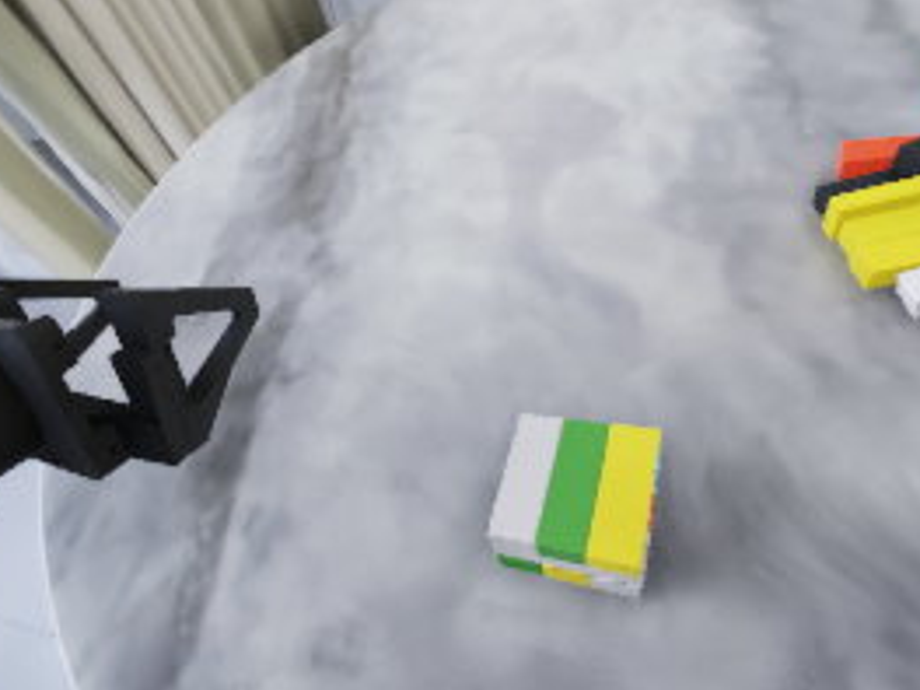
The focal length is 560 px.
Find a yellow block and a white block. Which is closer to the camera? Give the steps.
Yellow block: at (631, 513), depth ≈ 18.1 cm
White block: at (522, 464), depth ≈ 20.4 cm
Comparison: 18.1 < 20.4
Answer: yellow block
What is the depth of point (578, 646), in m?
0.19
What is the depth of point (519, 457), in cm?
20.6
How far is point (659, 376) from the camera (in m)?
0.24
